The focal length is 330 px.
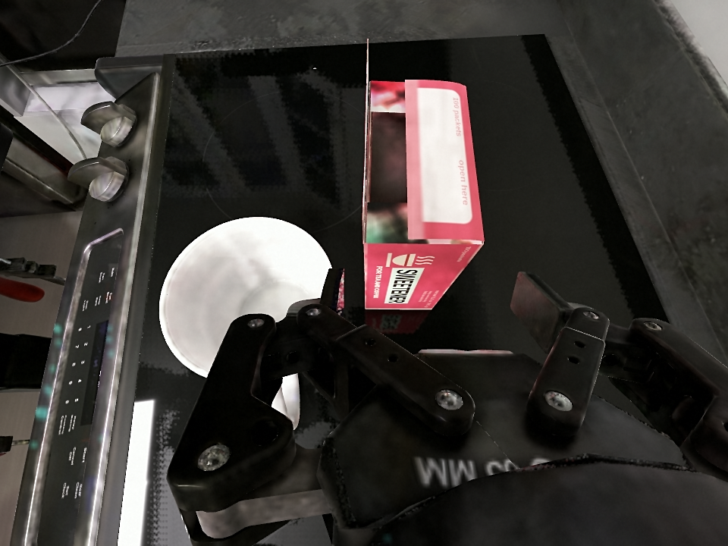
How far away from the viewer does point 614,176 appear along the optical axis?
0.378 meters

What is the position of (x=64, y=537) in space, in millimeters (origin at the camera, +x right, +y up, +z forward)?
(-249, -221, 285)

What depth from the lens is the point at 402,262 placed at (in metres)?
0.205

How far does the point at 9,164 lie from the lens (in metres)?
1.091

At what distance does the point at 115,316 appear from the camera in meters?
0.321

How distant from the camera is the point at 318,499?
7.0 centimetres

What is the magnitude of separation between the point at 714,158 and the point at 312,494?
44.2 cm

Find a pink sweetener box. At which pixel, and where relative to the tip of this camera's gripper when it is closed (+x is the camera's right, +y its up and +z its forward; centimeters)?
[422,207], offset (0.0, 3.9, 1.2)

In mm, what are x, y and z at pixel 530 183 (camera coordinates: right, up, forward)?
(195, 104, 369)

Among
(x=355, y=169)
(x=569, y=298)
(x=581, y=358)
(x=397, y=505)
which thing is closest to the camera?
(x=397, y=505)

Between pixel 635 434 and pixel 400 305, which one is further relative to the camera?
pixel 400 305

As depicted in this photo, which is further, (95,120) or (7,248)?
(7,248)

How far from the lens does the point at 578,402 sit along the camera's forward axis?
0.240 ft

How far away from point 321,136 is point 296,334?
337 mm

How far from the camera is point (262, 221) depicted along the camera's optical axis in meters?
0.254

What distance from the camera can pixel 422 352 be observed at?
10.1 cm

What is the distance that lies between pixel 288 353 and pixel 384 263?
0.108 m

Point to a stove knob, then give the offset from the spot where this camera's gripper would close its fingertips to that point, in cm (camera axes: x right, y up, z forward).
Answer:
[110, 120], offset (-33.2, 18.3, 22.8)
